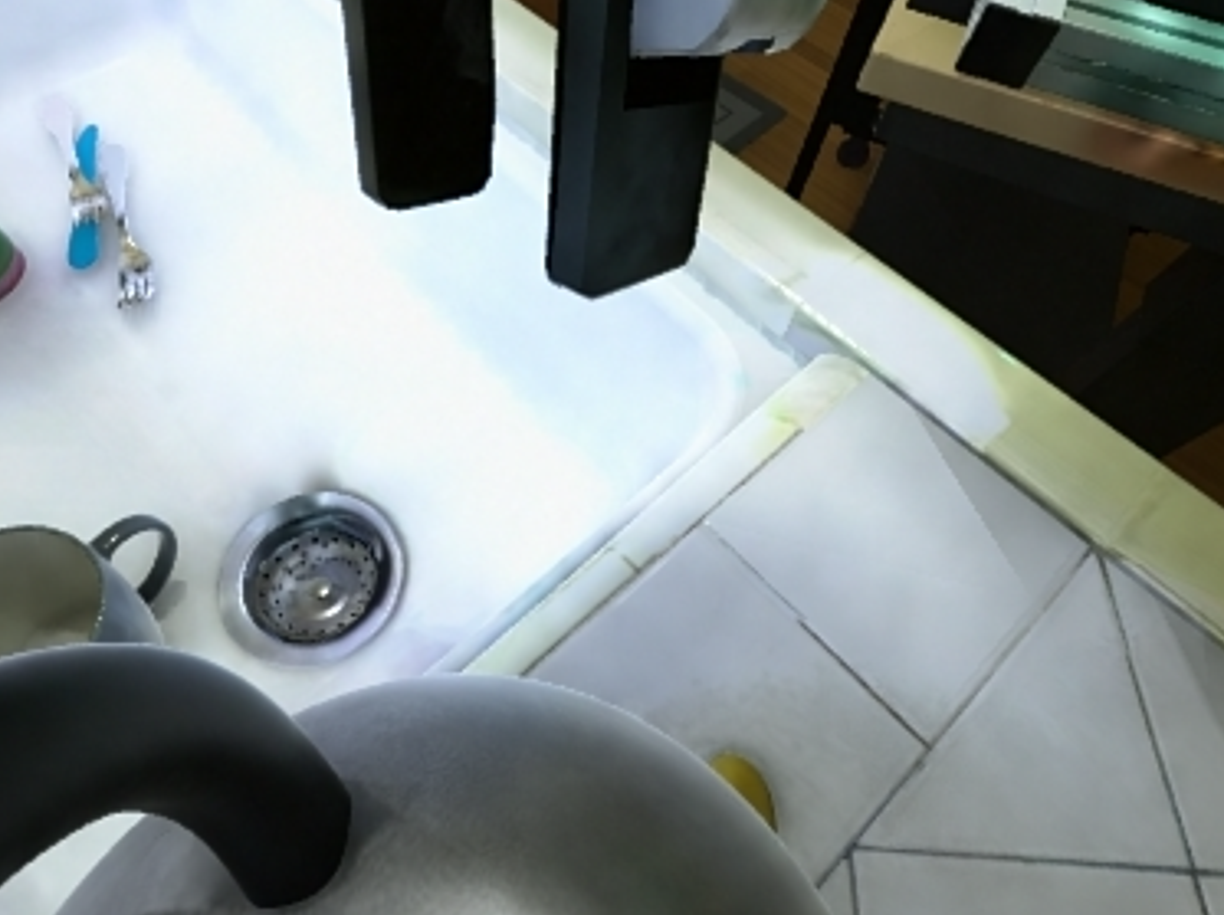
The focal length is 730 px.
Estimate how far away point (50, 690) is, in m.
0.067
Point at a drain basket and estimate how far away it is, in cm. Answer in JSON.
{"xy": [316, 601], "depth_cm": 47.5}
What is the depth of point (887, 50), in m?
0.425
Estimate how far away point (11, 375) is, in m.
0.520
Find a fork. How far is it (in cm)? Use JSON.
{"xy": [129, 267], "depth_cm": 56.7}
